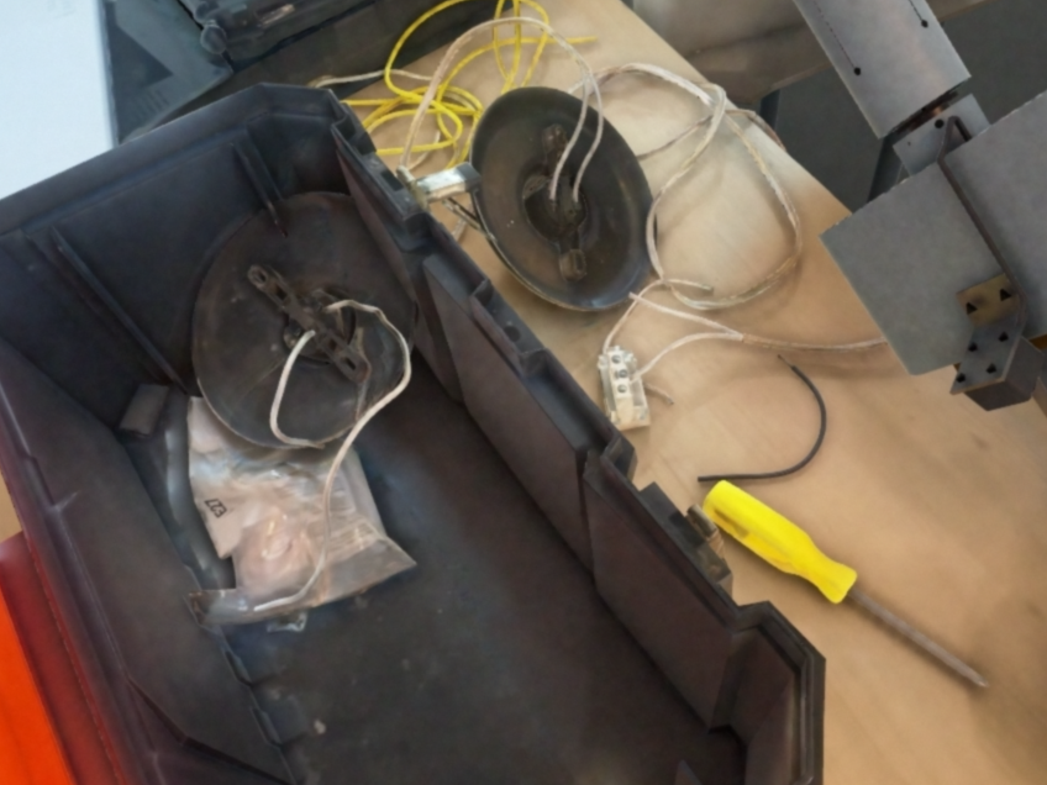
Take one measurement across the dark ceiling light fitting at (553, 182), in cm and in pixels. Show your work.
Actual span ≈ 14.4 cm
Endpoints: (508, 91), (615, 306)
Span in pixels = √((615 − 508)² + (306 − 91)²) = 240 px
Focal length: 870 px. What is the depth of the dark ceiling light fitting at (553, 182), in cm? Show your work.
Distance from the camera = focal length × actual span ÷ span in pixels = 870 × 14.4 ÷ 240 = 52.2 cm
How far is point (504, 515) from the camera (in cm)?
47.7
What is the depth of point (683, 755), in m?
0.408
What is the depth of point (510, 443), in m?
0.455
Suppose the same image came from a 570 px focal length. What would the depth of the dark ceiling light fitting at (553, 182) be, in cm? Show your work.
Distance from the camera = focal length × actual span ÷ span in pixels = 570 × 14.4 ÷ 240 = 34.2 cm
